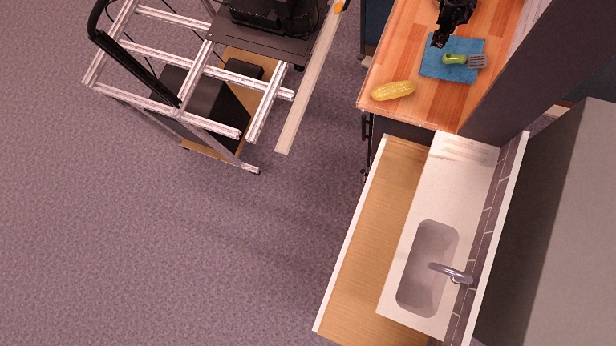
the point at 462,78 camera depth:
2.3 feet
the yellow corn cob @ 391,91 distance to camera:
2.3 feet
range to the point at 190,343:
3.9 feet
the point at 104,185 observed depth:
4.6 feet
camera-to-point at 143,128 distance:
4.7 feet
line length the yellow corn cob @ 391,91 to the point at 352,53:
2.4 feet
